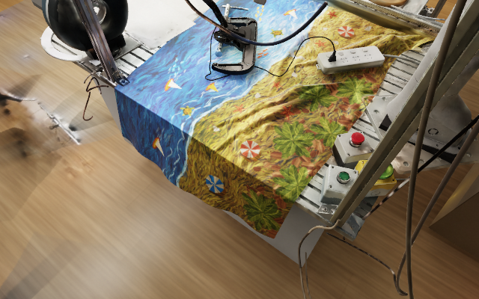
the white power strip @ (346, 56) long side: 22.6 centimeters
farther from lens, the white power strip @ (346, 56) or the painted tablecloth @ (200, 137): The white power strip
